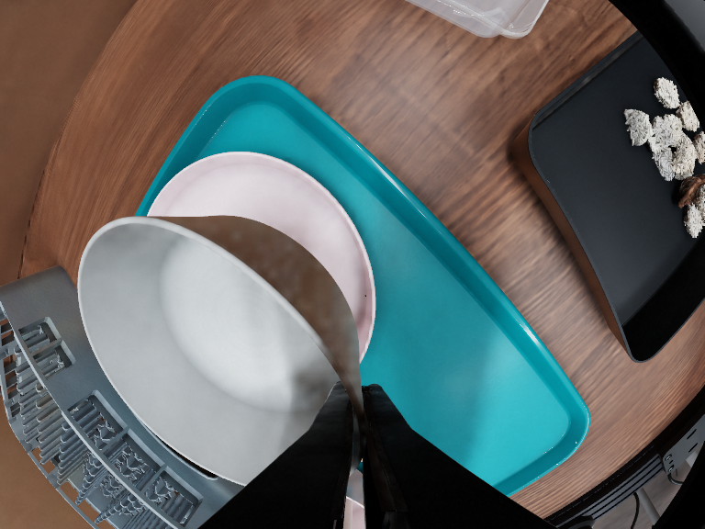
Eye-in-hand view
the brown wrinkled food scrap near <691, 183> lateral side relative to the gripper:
right
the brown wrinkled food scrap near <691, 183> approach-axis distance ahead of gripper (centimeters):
7
